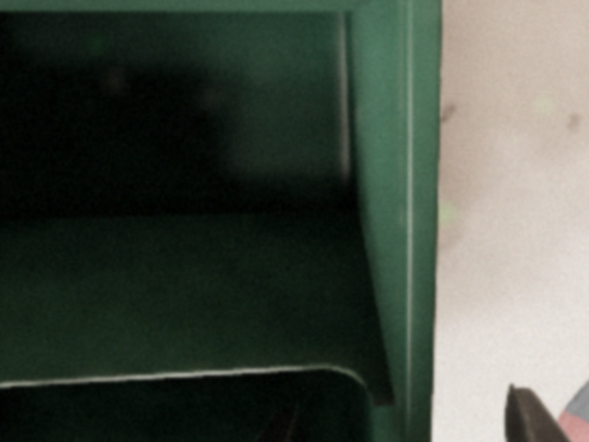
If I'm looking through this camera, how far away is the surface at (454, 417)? 169 mm
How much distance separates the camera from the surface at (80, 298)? 115 mm
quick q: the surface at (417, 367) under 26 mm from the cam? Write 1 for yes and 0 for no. 0
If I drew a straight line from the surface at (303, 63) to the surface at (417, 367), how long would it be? 93 mm
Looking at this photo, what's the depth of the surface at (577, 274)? 142 mm
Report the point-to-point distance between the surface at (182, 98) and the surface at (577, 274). 128 mm
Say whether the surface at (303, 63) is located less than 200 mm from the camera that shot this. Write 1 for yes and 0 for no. 1
